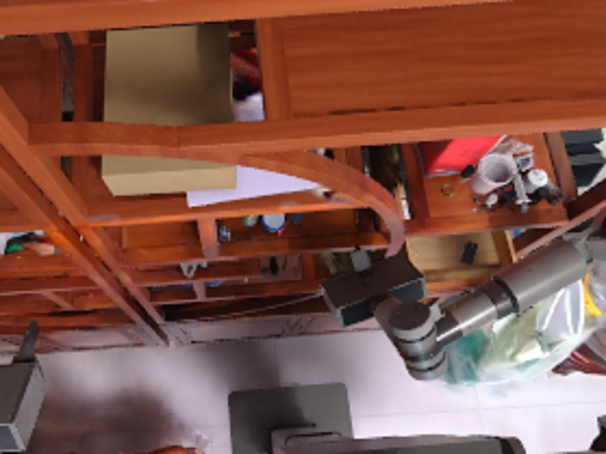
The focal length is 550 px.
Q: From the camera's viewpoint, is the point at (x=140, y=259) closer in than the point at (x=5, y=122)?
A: no
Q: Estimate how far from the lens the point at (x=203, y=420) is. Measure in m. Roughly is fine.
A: 2.16 m
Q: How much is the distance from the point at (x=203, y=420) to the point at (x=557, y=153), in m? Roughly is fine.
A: 1.64 m
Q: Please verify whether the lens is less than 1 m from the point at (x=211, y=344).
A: no
